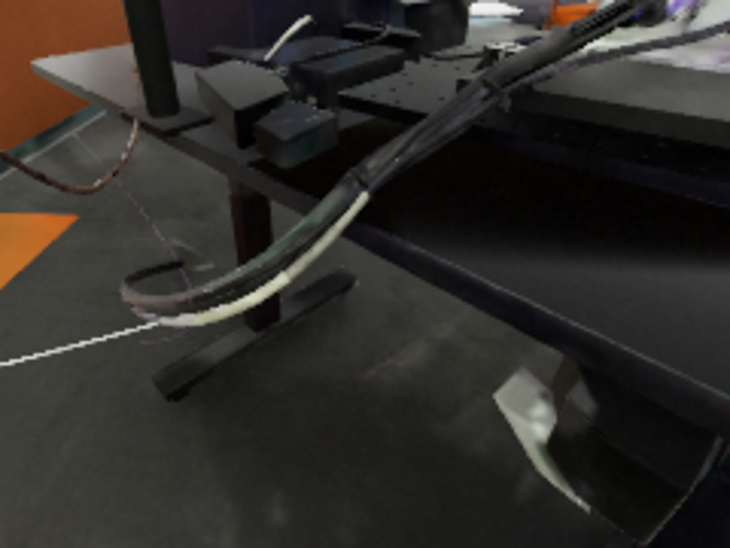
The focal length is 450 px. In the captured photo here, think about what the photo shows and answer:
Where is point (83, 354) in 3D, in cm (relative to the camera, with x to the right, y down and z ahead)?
(-76.3, 20.7, 107.8)

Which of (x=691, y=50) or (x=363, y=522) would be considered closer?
(x=691, y=50)

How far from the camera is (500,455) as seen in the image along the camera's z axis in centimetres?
100.0

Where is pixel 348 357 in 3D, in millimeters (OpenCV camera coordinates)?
(-76, 201, 1167)

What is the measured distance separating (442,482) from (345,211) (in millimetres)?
835

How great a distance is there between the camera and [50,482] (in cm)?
81.7

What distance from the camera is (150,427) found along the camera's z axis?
94.0 cm

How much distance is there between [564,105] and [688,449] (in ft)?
0.584

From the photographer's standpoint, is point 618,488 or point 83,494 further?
point 83,494

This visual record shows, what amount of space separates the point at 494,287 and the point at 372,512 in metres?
0.789

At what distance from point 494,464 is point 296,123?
2.857 feet

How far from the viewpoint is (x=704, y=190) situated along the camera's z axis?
27.4 cm

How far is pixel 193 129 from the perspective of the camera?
356 millimetres

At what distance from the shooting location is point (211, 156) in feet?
1.064

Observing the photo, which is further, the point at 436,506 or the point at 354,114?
the point at 436,506

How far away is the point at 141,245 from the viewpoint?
4.923ft

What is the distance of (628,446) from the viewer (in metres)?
0.171
